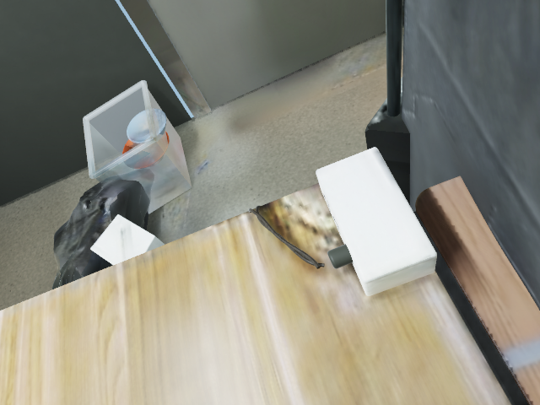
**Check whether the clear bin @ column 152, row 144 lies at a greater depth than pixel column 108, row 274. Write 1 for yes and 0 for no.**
1

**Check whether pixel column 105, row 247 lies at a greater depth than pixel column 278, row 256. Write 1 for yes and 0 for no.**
1

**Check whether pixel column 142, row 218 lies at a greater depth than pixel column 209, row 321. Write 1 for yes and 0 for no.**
1

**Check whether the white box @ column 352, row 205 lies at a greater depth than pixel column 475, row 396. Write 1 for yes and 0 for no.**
1

